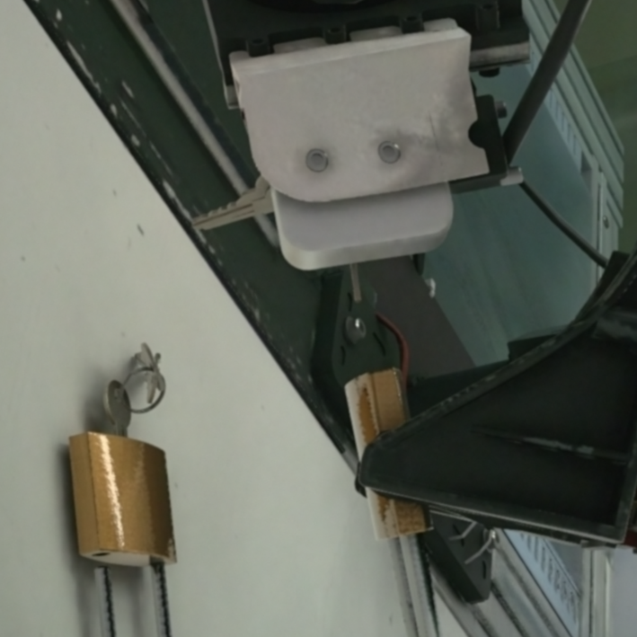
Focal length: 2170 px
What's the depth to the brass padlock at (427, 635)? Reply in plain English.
Relative to the camera, the brass padlock at (427, 635) sits at a depth of 64.8 centimetres.
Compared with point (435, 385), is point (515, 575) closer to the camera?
No
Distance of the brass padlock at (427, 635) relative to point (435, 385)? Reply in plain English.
The direct distance between point (435, 385) and the brass padlock at (427, 635) works out to 43.4 centimetres.
